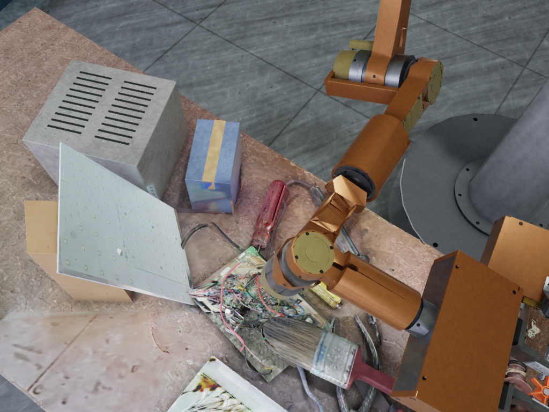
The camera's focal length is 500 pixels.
<question>Range to the blue carton at (218, 141)?</question>
<answer>0.707 m</answer>
<question>Range to the thin flat panel at (142, 230)?</question>
<answer>0.638 m</answer>
<question>Range to the paint brush at (312, 345)?</question>
<answer>0.613 m</answer>
<question>Range to the red screwdriver at (271, 216)?</question>
<answer>0.718 m</answer>
<question>Range to point (197, 358)?</question>
<answer>0.645 m</answer>
